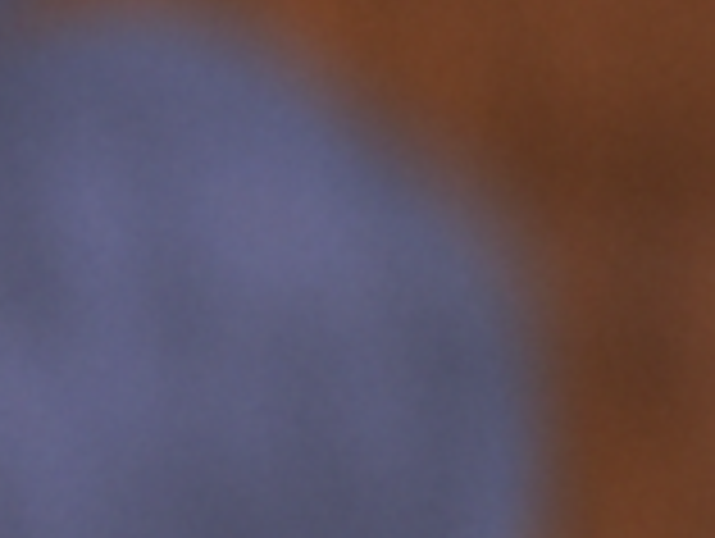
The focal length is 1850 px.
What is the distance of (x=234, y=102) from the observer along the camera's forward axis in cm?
9.7

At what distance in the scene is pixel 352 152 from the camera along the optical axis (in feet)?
0.32

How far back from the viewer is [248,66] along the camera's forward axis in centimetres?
9.6

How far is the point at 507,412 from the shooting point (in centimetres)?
10.7

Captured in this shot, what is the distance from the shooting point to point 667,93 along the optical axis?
3.82 inches

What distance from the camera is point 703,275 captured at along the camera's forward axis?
10.3 cm

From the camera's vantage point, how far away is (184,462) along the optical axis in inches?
4.27

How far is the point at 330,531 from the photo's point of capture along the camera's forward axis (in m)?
0.11
